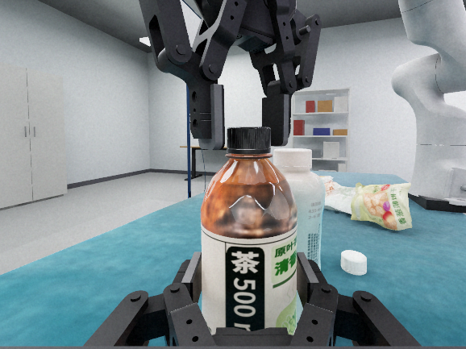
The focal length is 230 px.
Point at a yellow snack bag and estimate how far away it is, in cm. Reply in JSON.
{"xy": [392, 210], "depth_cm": 43.5}
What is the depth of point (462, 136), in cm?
55.9
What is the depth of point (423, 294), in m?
0.264
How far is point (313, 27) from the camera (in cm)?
17.5
